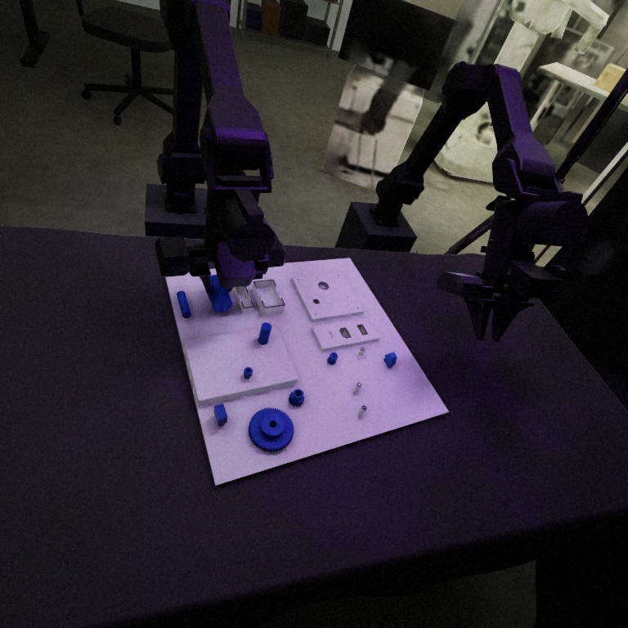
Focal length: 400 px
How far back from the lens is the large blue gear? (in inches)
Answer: 20.7
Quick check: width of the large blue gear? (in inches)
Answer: 2.4
